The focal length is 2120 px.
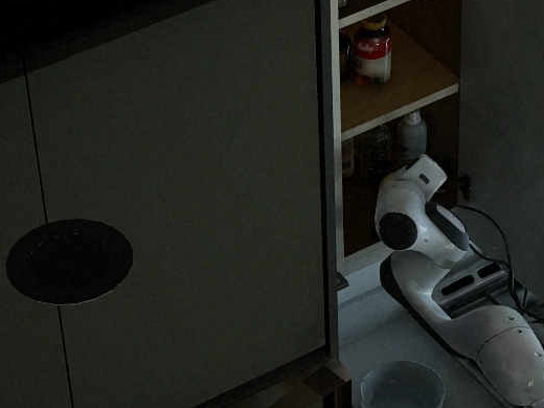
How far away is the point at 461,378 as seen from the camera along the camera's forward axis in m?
4.59

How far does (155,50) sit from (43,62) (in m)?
0.17

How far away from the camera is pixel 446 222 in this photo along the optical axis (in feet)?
12.30

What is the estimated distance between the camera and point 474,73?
3.91 metres

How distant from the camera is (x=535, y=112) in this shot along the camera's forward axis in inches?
149.15

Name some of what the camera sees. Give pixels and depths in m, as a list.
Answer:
- grey bowl [420,402]: 4.530 m

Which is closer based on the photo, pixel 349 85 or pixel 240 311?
pixel 240 311

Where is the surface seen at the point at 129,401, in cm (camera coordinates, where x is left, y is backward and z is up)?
(21.7, -323.1, -30.0)

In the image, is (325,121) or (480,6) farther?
(480,6)

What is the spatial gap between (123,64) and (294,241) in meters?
0.51

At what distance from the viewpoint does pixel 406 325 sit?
471.7cm

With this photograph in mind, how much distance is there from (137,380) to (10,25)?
664 mm

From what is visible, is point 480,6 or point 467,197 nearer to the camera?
point 480,6

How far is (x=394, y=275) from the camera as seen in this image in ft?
12.43

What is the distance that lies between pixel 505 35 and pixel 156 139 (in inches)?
39.95

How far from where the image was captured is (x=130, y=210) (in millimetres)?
3009

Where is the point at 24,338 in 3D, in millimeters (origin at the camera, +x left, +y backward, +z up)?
(354, -3033, -192)

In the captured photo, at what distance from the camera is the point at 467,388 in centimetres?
456.3
